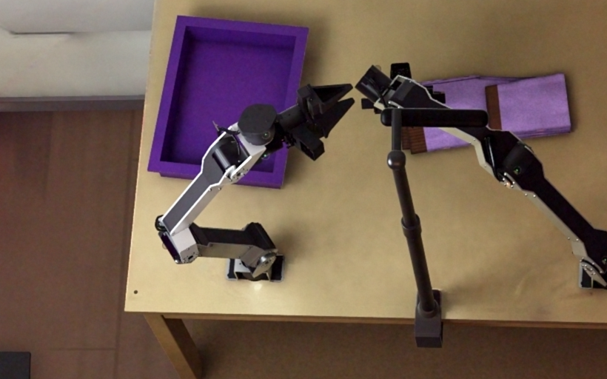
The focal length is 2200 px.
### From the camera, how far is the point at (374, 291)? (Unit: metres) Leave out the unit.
4.32

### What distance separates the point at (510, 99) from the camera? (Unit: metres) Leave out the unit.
4.42

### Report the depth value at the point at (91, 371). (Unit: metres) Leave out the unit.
5.15

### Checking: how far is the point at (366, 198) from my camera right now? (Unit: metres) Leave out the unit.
4.40

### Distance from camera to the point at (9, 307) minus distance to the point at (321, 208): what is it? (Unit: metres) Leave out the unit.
0.83

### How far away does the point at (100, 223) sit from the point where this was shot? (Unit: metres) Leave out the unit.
5.28

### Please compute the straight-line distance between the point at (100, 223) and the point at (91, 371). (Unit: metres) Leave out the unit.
0.37

